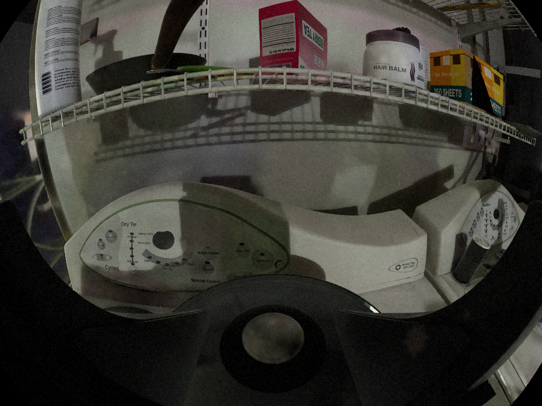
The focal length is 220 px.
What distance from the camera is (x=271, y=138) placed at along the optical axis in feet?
1.774

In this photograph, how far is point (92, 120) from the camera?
1.421 feet

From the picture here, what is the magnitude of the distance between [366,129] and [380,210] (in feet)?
0.953

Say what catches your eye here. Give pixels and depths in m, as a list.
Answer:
- dark can [462, 270]: 0.274 m

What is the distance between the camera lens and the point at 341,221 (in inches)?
14.32

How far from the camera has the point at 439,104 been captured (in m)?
0.221

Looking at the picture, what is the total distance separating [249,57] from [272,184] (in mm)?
345

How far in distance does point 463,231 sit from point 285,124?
487 mm

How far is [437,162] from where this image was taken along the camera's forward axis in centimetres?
63.2

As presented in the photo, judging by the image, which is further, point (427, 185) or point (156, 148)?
point (427, 185)

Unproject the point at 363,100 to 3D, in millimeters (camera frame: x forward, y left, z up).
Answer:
(520, -257, 287)

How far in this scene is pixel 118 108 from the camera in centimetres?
18.3

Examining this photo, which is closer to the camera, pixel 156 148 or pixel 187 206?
pixel 187 206

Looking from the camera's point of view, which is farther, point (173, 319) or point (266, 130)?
point (266, 130)

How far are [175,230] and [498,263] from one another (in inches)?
12.47

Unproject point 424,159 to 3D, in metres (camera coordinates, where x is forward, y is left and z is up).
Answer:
(0.621, -0.540, 0.152)

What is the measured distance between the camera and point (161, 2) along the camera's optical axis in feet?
1.094

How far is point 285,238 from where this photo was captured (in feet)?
0.962
